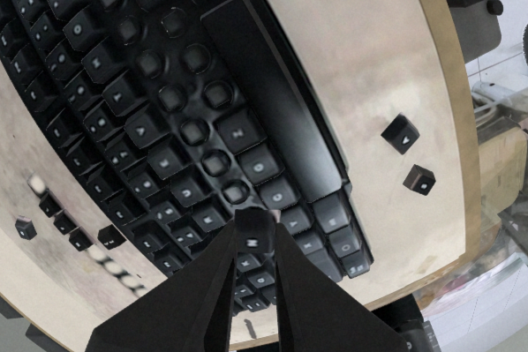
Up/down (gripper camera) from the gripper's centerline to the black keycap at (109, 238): Down.
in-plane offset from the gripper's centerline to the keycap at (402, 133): Right 7.7 cm / up 2.9 cm.
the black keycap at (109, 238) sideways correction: Left 10.6 cm.
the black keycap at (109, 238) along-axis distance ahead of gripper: 3.8 cm.
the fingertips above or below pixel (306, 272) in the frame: Above.
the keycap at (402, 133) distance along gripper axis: 4.1 cm.
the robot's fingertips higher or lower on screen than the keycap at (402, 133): Lower.
